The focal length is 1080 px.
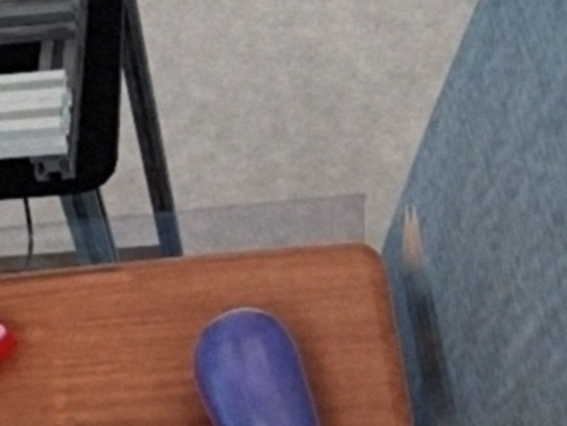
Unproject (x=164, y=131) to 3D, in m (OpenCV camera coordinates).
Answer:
(-0.159, -0.108, 1.433)

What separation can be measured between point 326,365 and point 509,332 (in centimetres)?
6.9

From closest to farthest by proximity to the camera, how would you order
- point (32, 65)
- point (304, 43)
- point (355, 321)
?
1. point (355, 321)
2. point (32, 65)
3. point (304, 43)

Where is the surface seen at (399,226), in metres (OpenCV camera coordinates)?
(0.056, 0.007, 0.526)

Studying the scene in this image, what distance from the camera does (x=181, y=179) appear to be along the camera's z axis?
1.38 metres

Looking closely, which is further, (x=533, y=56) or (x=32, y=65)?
(x=32, y=65)

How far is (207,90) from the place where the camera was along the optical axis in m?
1.48

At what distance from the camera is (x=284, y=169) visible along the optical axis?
4.530 ft

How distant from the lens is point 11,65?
22.95 inches

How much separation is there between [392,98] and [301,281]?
1037mm

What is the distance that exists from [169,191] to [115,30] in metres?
0.42

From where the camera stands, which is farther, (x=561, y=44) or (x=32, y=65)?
(x=32, y=65)

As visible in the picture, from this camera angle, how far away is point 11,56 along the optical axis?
1.928ft

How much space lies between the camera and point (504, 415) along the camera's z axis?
1.315 ft

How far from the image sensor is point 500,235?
411 millimetres

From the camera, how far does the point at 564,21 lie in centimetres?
37.1

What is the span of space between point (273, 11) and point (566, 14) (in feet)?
4.04

